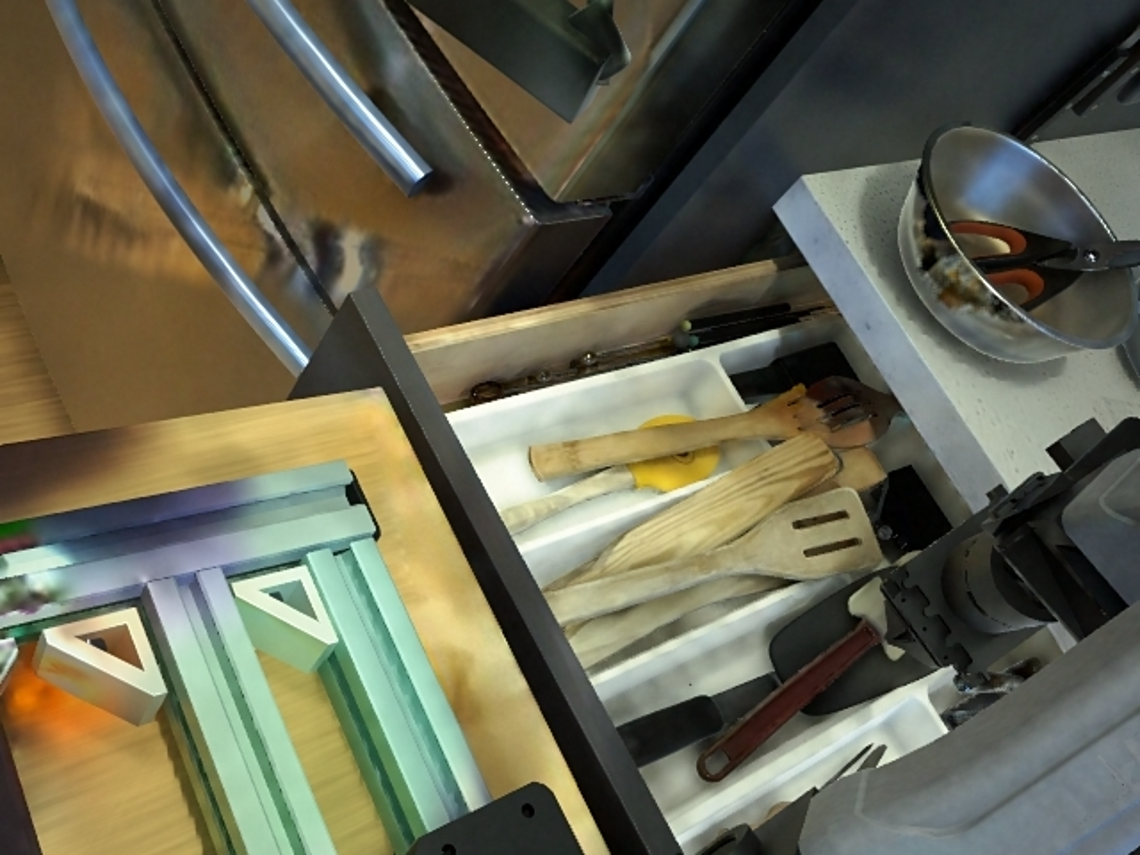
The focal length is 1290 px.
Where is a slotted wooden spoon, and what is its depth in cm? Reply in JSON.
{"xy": [857, 431], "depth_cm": 95.6}
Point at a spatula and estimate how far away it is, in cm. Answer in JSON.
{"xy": [766, 716], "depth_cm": 84.0}
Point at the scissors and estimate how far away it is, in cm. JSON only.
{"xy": [1012, 268], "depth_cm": 93.6}
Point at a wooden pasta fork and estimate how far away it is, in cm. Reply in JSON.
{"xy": [752, 426], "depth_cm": 93.8}
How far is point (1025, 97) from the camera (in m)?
1.035
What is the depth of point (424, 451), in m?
0.718
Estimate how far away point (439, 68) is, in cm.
88.5
